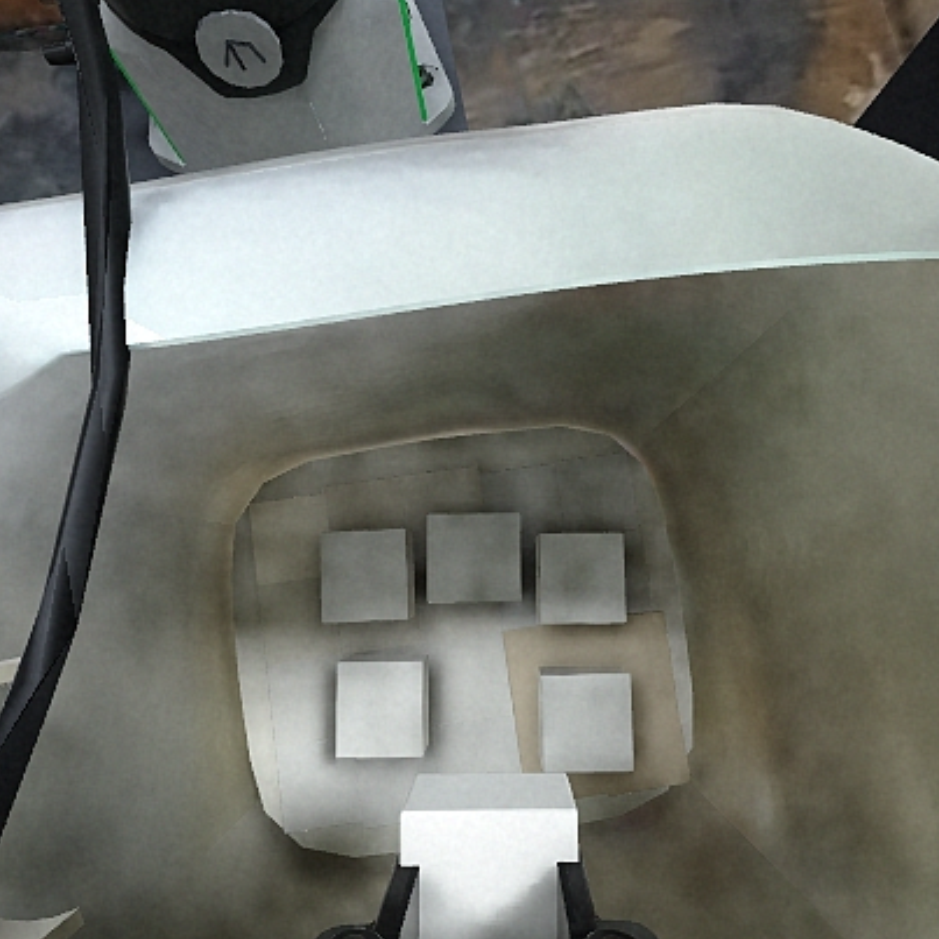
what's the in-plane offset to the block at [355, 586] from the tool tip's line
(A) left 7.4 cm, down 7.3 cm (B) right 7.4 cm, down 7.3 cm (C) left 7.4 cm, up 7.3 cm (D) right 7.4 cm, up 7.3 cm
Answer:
(C) left 7.4 cm, up 7.3 cm
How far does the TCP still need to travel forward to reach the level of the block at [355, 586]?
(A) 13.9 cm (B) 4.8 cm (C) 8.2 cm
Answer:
(A) 13.9 cm
